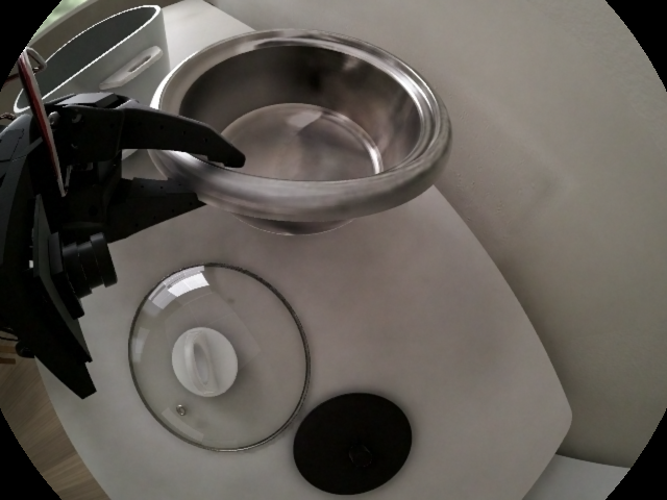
Q1. From where this photo was taken, how far away is the steel pot located at (367, 148)?
A1. roughly 25.7 centimeters

Q2. Calculate the distance from the steel pot located at (367, 148) to pixel (426, 359).
A2. roughly 23.7 centimeters

Q3. How far from the camera would you say the glass lid located at (177, 349) is?
A3. roughly 18.7 centimeters

Q4. Out of pixel (543, 115) and pixel (213, 153), which one is the farther away?
A4. pixel (543, 115)

Q5. How far from the camera would you say pixel (251, 34) is?
A5. roughly 17.0 centimeters

Q6. 6 centimeters — is pixel (117, 179) closer than that to the camera?
A6. nope

Q7. What's the distance between pixel (449, 301) and the glass lid located at (177, 349)?
A7. roughly 28.9 centimeters

